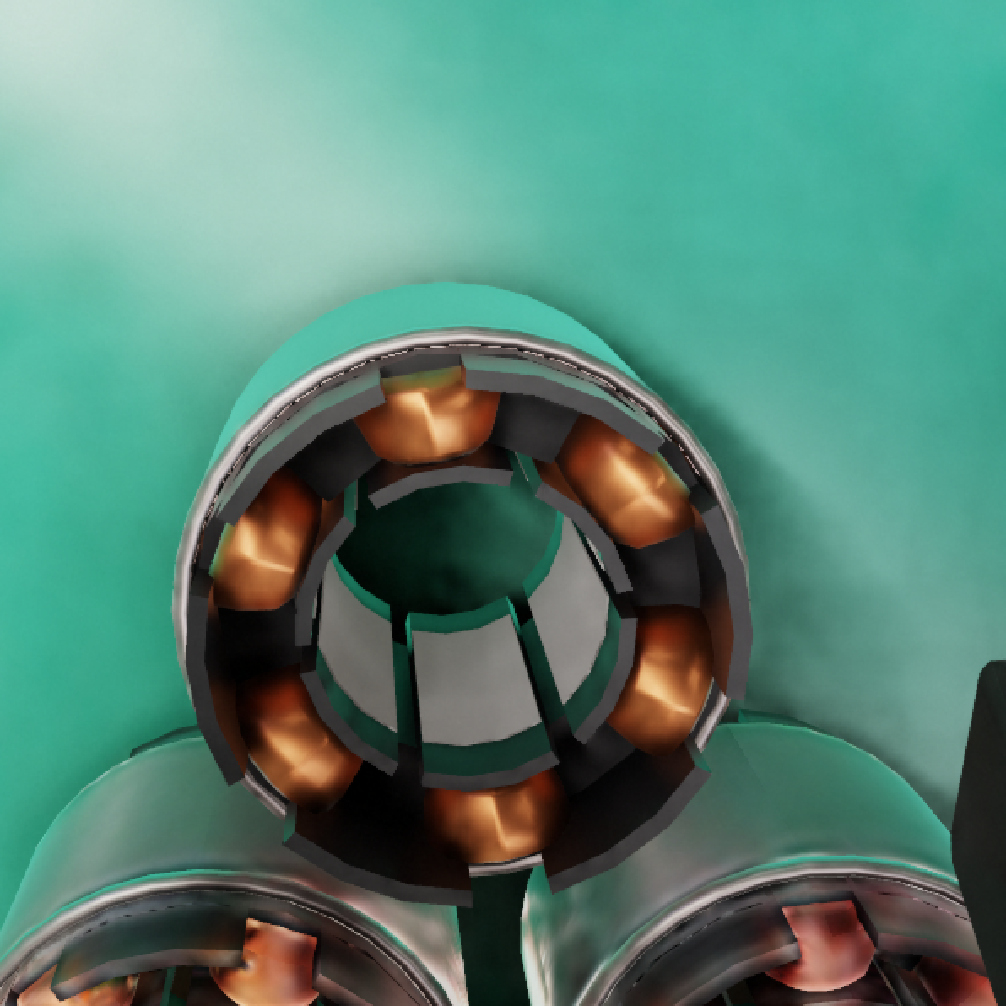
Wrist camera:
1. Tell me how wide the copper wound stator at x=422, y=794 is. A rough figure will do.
4 cm
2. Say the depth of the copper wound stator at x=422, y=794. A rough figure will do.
12 cm
